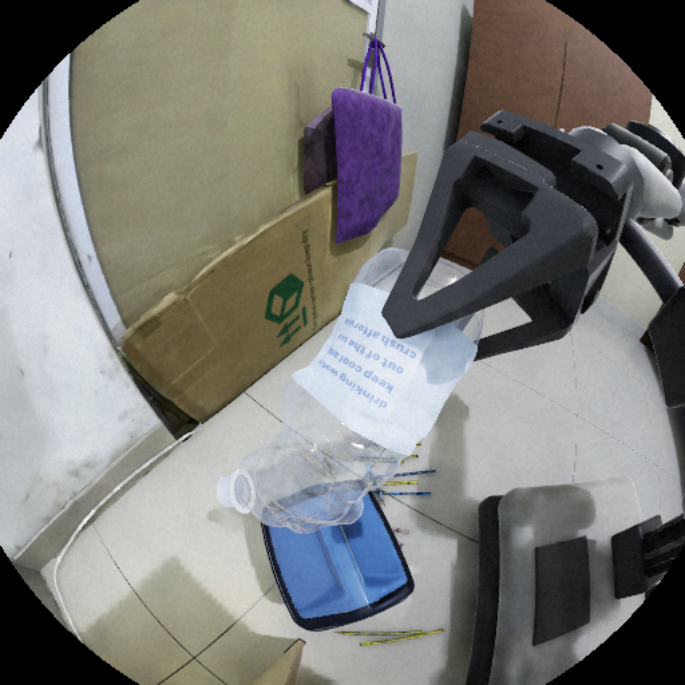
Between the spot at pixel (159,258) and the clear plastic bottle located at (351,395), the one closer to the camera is the clear plastic bottle located at (351,395).
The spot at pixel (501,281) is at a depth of 71 millimeters.
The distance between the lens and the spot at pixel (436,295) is 89 millimeters.
